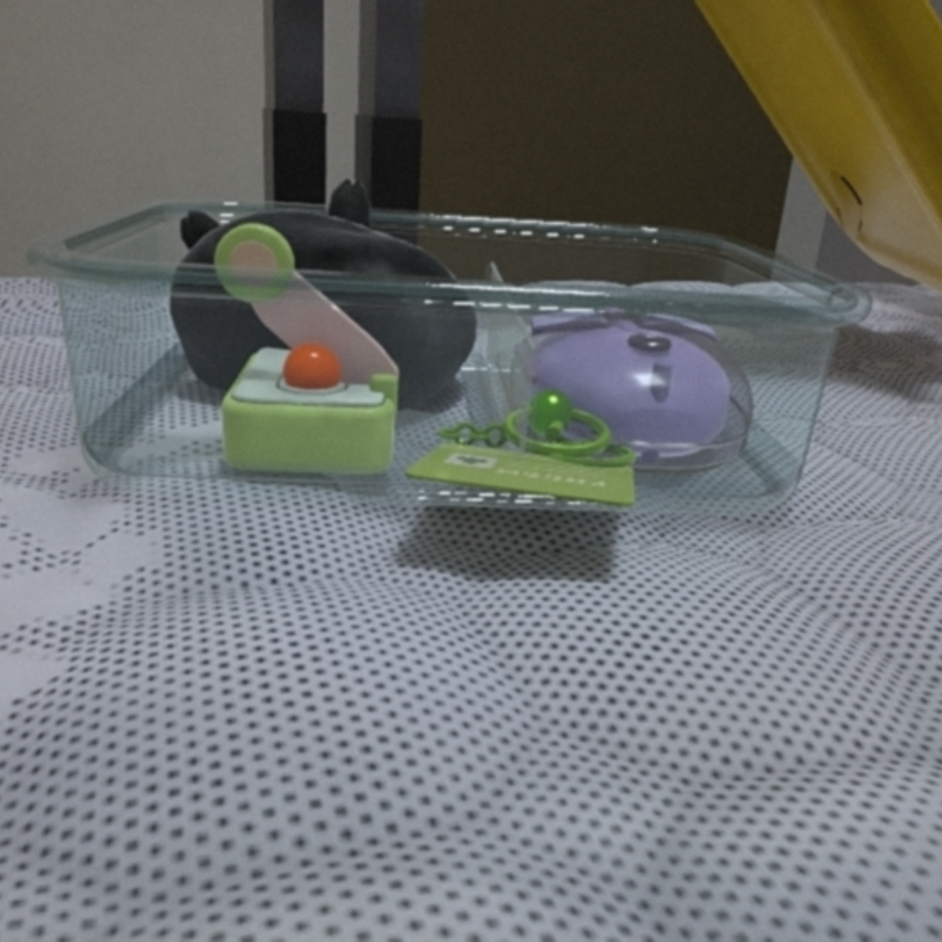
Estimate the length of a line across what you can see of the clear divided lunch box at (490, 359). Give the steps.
Real span ≈ 16.3 cm
Edges: (65, 341), (827, 374)
Apparent span = √((827 - 65)² + (374 - 341)²) = 763 px
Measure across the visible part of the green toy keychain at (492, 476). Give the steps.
Real span ≈ 4.6 cm
Edges: (405, 469), (634, 488)
Apparent span = √((634 - 405)² + (488 - 469)²) = 230 px
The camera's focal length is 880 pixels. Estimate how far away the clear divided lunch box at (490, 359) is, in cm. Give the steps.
Depth = focal length × real span / apparent span = 880 × 16.3 / 763 = 18.8 cm
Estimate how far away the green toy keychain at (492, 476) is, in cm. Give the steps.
Depth = focal length × real span / apparent span = 880 × 4.6 / 230 = 17.6 cm
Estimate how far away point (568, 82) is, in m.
1.64
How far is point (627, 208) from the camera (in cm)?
176.8
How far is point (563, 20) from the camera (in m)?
1.59
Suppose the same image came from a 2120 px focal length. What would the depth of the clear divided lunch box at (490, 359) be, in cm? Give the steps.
Depth = focal length × real span / apparent span = 2120 × 16.3 / 763 = 45.3 cm
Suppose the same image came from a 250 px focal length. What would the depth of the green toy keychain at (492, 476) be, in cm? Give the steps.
Depth = focal length × real span / apparent span = 250 × 4.6 / 230 = 5.0 cm
